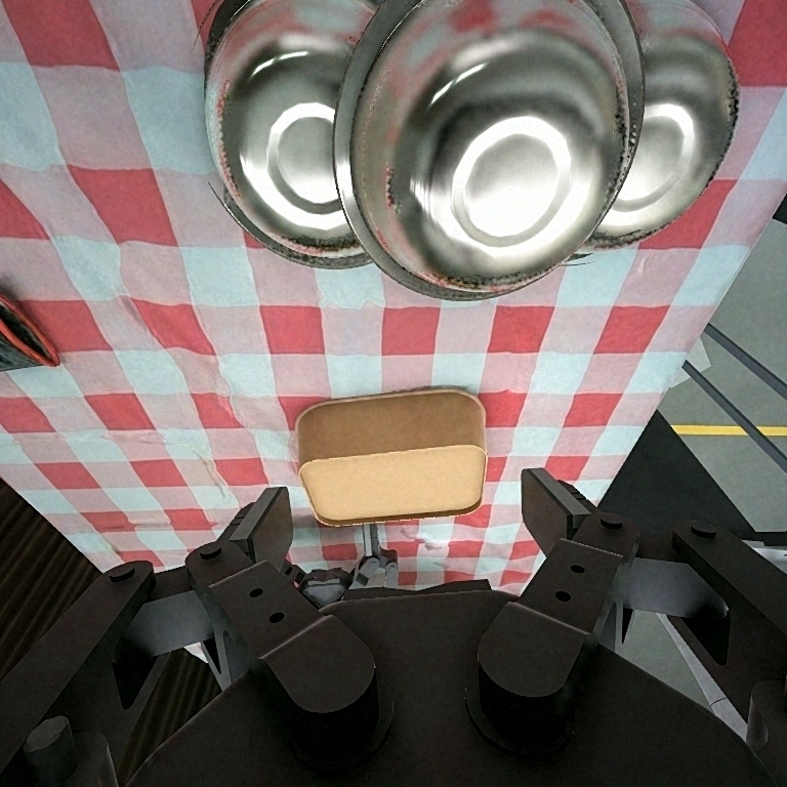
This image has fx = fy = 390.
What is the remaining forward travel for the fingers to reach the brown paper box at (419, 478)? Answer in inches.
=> About 6.2 in, forward only.
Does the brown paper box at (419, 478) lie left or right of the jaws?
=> Pretty sure it's right.
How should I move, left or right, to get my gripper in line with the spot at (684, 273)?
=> The answer is right.
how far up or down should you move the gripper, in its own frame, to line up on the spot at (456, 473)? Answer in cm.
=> Move 5.7 cm down.
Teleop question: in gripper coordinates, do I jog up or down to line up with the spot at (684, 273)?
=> Go up.
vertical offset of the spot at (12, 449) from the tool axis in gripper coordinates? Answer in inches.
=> It's 1.8 in down.
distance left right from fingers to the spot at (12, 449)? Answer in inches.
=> Approximately 13.2 in left.
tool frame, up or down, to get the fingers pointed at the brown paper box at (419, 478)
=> It's down.
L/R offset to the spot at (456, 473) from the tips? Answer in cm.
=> Probably 4.8 cm right.
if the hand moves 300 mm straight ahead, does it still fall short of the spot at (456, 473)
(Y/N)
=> N
